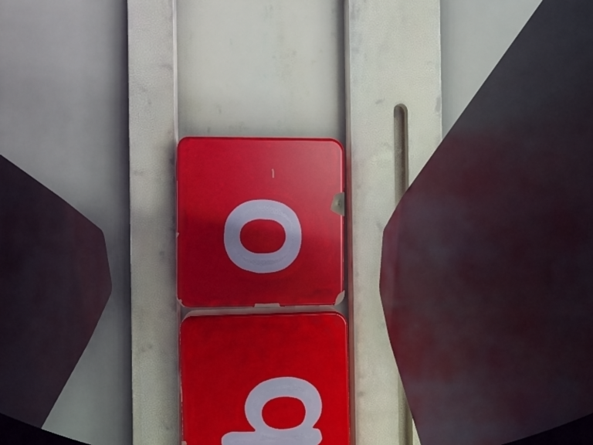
1. Give me the range from the camera to the spot at pixel column 335, row 290. Answer in centimetres. Number only.
12.1
2. Report the depth value at the spot at pixel column 355, row 169. Answer in centimetres. Number only.
12.6
3. Guess how far the spot at pixel column 235, row 397 is from the lens. Answer in centimetres. Number only.
11.9
4. Compute the depth of the spot at pixel column 102, row 130 in camera coordinates. Answer in centimetres. Number only.
13.0
5. Say the depth of the spot at pixel column 435, row 127. Answer in centimetres. Number only.
12.8
6. distance camera the spot at pixel column 276, row 161
Answer in centimetres. Number only.
12.1
7. Work out how far the spot at pixel column 9, row 122 is from the camera's viewpoint. Answer in centimetres. Number only.
12.8
8. Measure how far the spot at pixel column 102, row 130 and the spot at pixel column 335, row 290 are from each other. Answer in centimetres. Number only.
5.7
